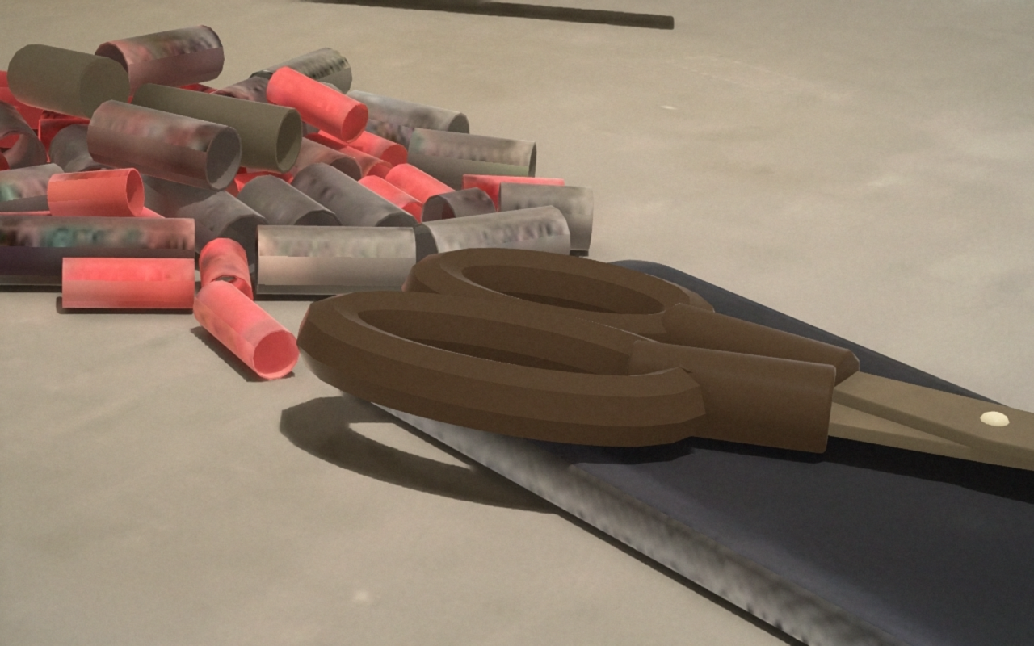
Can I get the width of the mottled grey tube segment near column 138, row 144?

roughly 1 cm

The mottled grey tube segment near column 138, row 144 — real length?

roughly 3 cm

